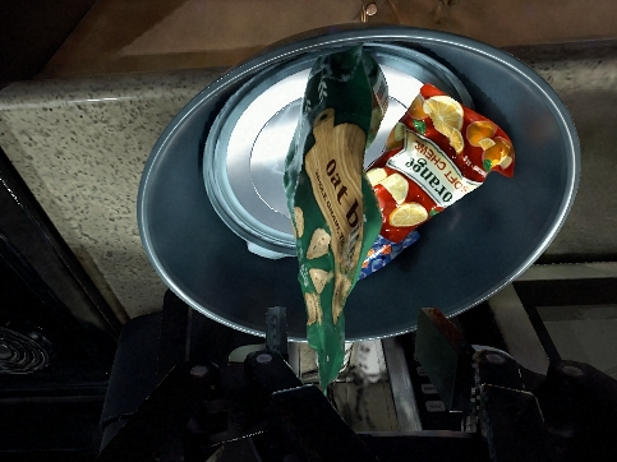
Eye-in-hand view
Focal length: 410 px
Query: Hey, which is nearer the camera, the green sachet at (332, 114) or the point at (90, 135)?
Result: The green sachet at (332, 114)
Query: Tell me how far into the scene the point at (90, 266) sits, measured from the camera.
Result: About 487 mm
Query: What is the true 3D distance from the green sachet at (332, 114) to the red sachet at (423, 149)?
Result: About 124 mm
Query: Quick sanity check: the point at (277, 402) more than 160 mm out from the camera?
Result: No
Query: How far is it from the point at (584, 197) over to the point at (90, 266)?
Result: About 572 mm
